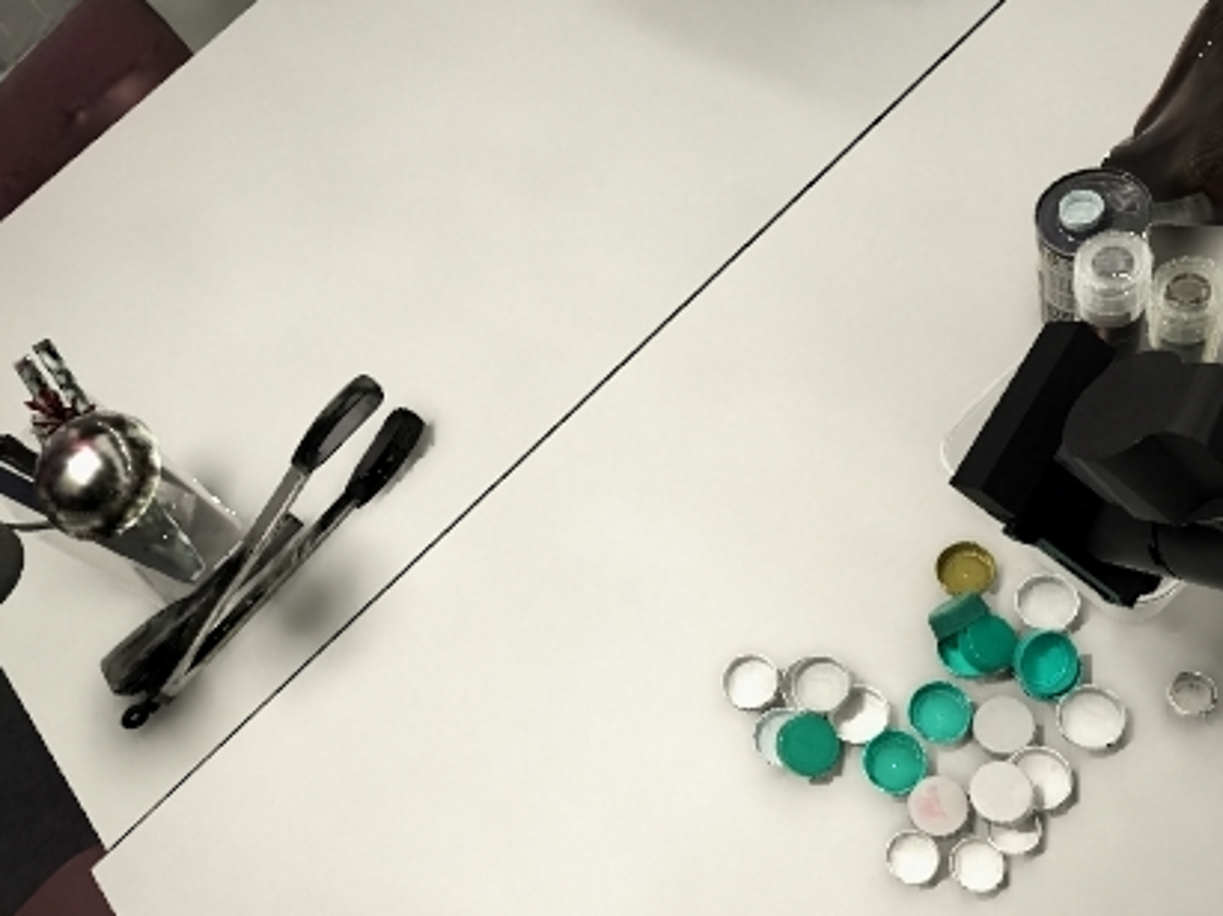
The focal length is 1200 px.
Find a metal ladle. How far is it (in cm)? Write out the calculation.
Pixel: (102, 483)
Edge pixels: (50, 520), (145, 425)
Apparent span = sqrt((145 - 50)^2 + (520 - 425)^2) = 134 px
Physical span: about 8.4 cm
Distance from the camera = focal length * physical span / apparent span = 1200 * 8.4 / 134 = 75.2 cm
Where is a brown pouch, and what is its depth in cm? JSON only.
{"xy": [1197, 150], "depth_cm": 84.4}
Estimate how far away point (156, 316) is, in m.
1.20
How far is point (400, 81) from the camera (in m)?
1.25
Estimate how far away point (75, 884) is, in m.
1.26
